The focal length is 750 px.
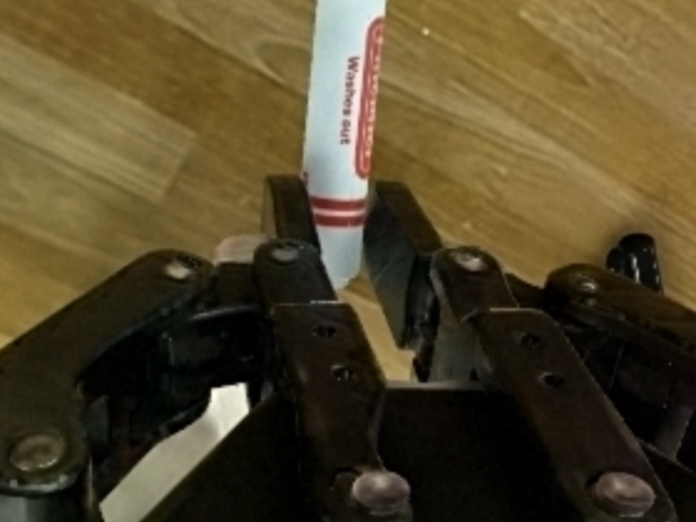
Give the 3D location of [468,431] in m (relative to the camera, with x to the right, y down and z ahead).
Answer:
(0.015, 0.021, 0.099)

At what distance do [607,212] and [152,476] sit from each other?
183 millimetres

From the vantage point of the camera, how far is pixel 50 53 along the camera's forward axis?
0.207m

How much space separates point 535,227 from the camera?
0.279 m

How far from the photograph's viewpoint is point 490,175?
0.264m

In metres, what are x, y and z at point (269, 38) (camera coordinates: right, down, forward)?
(-0.024, -0.068, 0.222)

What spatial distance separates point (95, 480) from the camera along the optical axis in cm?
10.6

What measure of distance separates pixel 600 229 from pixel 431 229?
153 mm

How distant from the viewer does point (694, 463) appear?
12.7 cm

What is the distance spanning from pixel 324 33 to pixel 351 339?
0.256 ft

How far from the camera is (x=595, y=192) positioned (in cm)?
27.8

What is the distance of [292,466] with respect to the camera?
8.8cm

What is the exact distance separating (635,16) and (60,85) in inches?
7.18

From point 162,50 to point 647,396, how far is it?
15.7cm

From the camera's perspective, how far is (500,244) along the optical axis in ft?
0.914

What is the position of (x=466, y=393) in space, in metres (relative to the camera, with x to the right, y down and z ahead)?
(0.015, 0.017, 0.105)

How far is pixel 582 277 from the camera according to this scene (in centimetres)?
13.3
